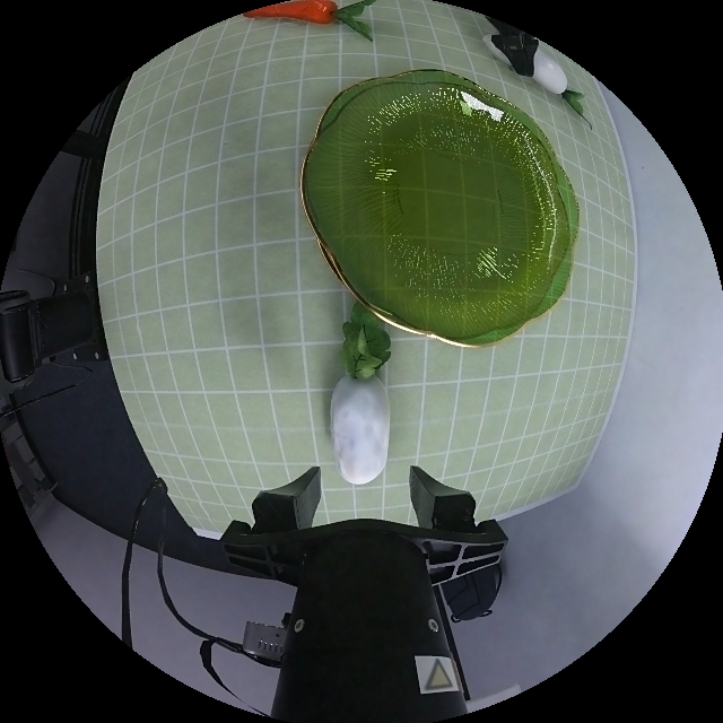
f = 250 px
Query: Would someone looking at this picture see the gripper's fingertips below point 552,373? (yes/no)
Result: Yes.
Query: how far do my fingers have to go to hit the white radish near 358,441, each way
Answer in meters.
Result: About 0.005 m to the left, 0.023 m up and 0.025 m forward.
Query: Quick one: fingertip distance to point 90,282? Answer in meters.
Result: Around 0.392 m to point 90,282.
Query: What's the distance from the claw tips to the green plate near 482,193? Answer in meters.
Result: Around 0.264 m, I'd say.
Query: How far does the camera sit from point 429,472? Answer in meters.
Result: The depth is 0.294 m.
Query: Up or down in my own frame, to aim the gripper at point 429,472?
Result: In the tool frame, pointing straight at point 429,472 requires the gripper to move down.
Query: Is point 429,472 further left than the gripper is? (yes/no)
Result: No.
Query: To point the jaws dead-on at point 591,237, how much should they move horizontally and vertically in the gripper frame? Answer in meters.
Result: I'd say 0.300 m to the right and 0.251 m up.
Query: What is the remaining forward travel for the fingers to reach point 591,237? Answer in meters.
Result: 0.047 m in the pointing direction.
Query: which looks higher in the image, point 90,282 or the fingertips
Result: Point 90,282 is higher in the image.
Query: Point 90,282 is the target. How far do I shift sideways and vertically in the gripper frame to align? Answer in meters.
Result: Aligning the claw with point 90,282 in the gripper frame takes 0.343 m to the left and 0.190 m up.
